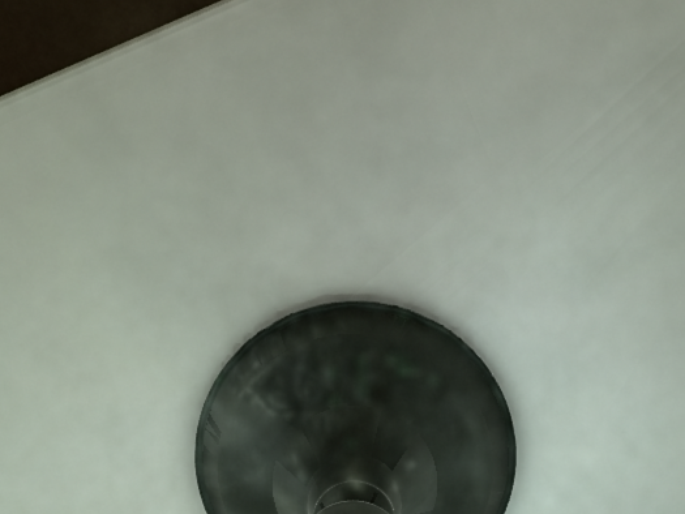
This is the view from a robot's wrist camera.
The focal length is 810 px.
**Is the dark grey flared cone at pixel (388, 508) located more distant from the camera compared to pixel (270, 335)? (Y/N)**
N

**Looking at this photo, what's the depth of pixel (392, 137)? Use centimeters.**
22.8 cm

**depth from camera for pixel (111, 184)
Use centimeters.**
23.2 cm

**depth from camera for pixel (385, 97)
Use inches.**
8.9 in

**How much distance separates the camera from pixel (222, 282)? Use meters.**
0.234 m

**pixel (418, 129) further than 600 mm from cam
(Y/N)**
N

